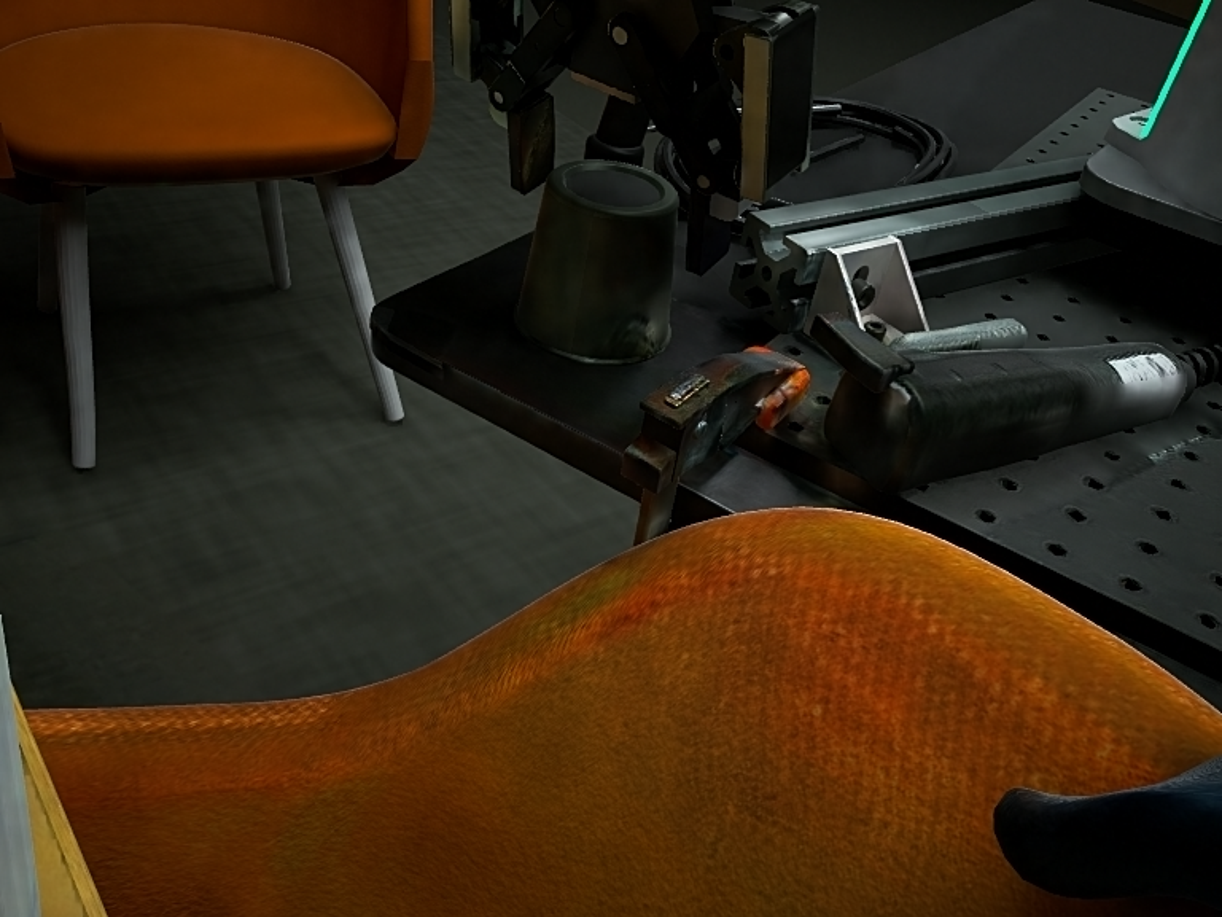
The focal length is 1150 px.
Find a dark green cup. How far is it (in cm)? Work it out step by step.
Position in the image: (576, 261)
Endpoints: (582, 362), (631, 164)
Size in the image = √((631 - 582)² + (362 - 164)²) = 204 px
True size ≈ 8.4 cm
Distance from the camera = focal length · true size / size in the image = 1150 · 8.4 / 204 = 47.4 cm
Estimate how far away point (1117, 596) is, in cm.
37.6
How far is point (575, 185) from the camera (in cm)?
45.4
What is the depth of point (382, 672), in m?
1.321
